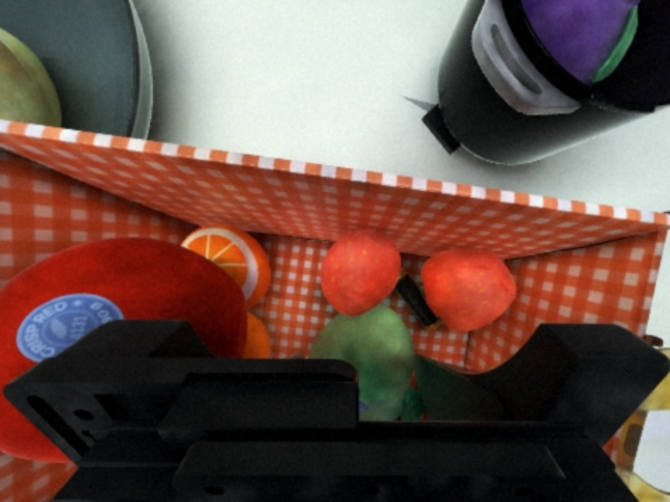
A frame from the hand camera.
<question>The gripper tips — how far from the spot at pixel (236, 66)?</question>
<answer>228 mm</answer>
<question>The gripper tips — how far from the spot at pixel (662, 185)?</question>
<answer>269 mm</answer>
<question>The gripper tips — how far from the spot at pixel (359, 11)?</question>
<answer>247 mm</answer>
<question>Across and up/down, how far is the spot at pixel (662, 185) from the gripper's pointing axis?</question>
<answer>right by 238 mm / up by 101 mm</answer>
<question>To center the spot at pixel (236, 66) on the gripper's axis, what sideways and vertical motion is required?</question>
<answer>left by 90 mm / up by 182 mm</answer>
